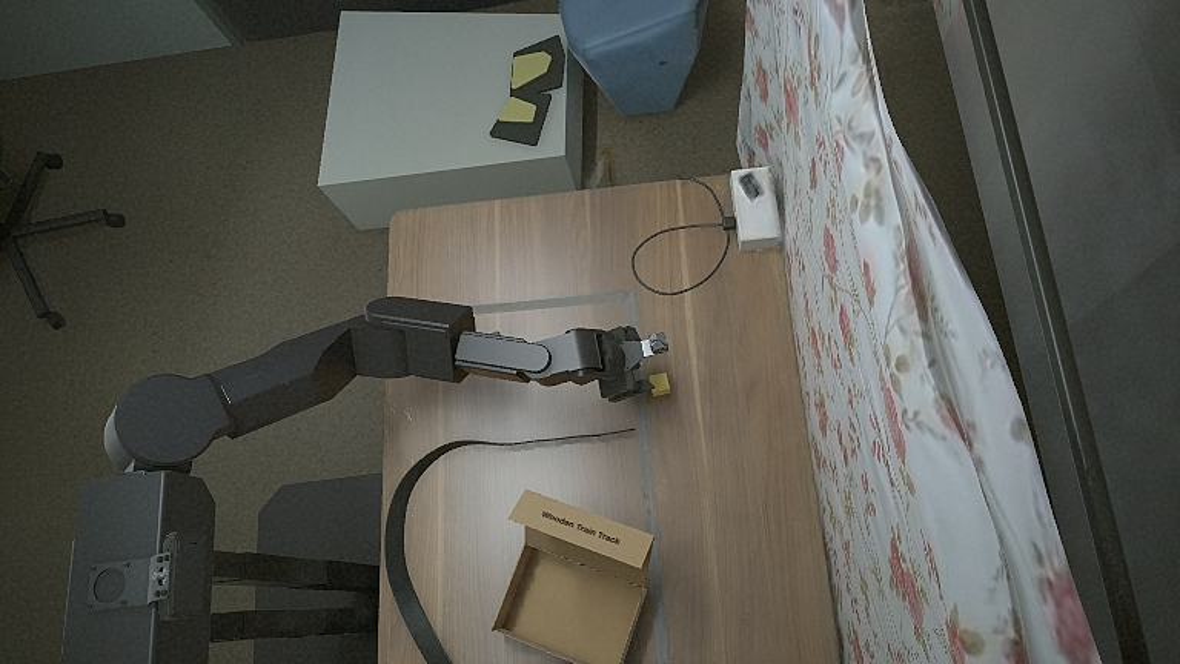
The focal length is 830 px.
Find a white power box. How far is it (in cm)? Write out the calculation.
Position in the image: (758, 232)
Endpoints: (750, 169), (761, 248)
Apparent size = √((761 - 750)² + (248 - 169)²) = 80 px
True size ≈ 14.5 cm
Depth = focal length × true size / apparent size = 830 × 14.5 / 80 = 150.4 cm
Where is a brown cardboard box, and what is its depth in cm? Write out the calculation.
Position in the image: (572, 618)
Endpoints: (516, 565), (641, 607)
Apparent size = √((641 - 516)² + (607 - 565)²) = 132 px
True size ≈ 21.1 cm
Depth = focal length × true size / apparent size = 830 × 21.1 / 132 = 132.7 cm
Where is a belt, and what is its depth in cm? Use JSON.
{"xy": [412, 618], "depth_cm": 135.4}
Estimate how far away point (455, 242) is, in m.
1.566
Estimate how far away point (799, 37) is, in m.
0.964
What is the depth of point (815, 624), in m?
1.278
